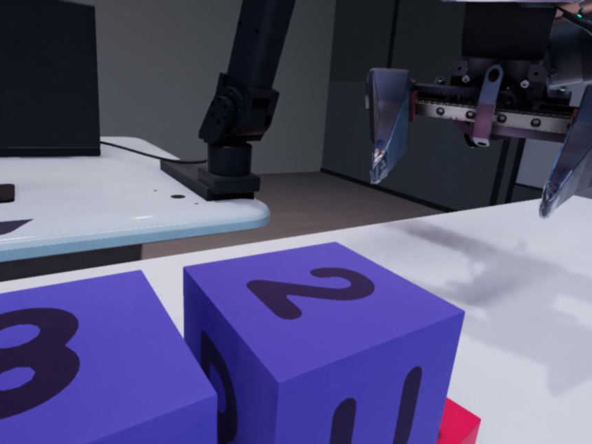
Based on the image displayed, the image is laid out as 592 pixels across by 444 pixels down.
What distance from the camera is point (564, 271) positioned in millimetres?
375

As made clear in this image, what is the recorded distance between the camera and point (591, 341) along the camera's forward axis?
0.258m

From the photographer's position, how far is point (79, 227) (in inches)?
16.84

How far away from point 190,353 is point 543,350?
0.844ft

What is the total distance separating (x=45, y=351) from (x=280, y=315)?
0.041 m

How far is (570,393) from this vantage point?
0.680 ft

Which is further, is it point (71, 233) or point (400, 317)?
point (71, 233)

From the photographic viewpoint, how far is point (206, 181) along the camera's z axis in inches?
21.67

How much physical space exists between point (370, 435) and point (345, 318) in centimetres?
2.5

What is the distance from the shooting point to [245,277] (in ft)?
0.319

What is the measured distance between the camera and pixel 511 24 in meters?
0.230

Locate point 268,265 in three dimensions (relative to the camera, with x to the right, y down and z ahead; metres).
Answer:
(-0.007, 0.012, 0.105)

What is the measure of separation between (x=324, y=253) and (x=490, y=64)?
204 millimetres

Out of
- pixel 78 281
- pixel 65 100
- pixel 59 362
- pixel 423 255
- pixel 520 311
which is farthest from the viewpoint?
pixel 65 100

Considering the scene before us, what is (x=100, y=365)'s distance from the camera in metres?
0.065

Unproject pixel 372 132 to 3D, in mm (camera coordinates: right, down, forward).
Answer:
(58, -67, 295)

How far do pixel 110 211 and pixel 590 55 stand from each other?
47.7 cm

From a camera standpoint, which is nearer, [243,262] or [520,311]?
[243,262]

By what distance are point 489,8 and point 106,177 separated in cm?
57.6

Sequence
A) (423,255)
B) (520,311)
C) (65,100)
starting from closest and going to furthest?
1. (520,311)
2. (423,255)
3. (65,100)

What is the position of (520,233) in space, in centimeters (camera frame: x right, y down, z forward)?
(28.8, 1.5, 49.0)

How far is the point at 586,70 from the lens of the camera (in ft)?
0.882

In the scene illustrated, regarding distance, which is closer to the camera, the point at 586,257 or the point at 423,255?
the point at 423,255
